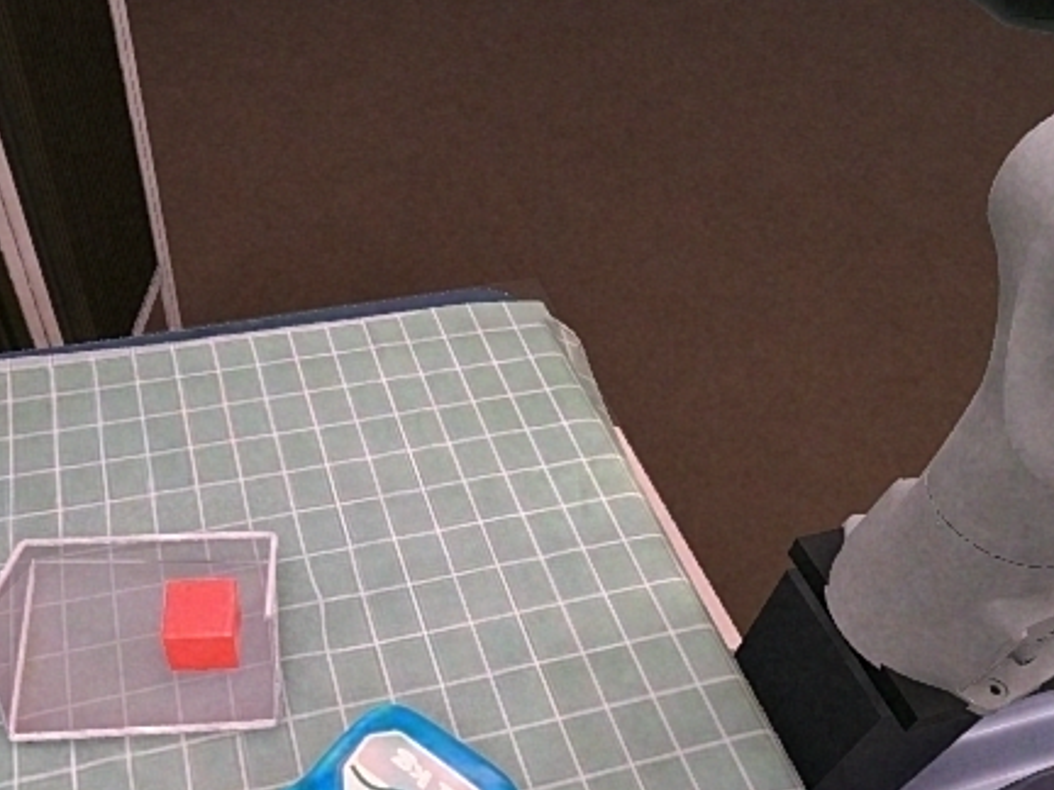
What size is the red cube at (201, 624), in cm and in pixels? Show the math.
Real size ≈ 6.7 cm
Edges: (201, 580), (201, 670)
Size in pixels = 670 − 580 = 90 px
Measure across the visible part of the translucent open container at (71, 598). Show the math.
Real size ≈ 15.4 cm
Edges: (122, 536), (129, 735)
Size in pixels = √((129 − 122)² + (735 − 536)²) = 199 px
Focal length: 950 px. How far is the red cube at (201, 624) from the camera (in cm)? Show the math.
Depth = focal length × real size ÷ size in pixels = 950 × 6.7 ÷ 90 = 70.7 cm
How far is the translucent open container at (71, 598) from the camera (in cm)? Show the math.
Depth = focal length × real size ÷ size in pixels = 950 × 15.4 ÷ 199 = 73.5 cm
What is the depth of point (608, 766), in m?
0.679
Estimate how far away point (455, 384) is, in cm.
92.1
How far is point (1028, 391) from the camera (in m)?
0.566
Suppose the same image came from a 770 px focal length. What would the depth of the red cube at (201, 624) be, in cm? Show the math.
Depth = focal length × real size ÷ size in pixels = 770 × 6.7 ÷ 90 = 57.3 cm
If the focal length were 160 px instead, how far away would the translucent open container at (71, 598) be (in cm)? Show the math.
Depth = focal length × real size ÷ size in pixels = 160 × 15.4 ÷ 199 = 12.4 cm
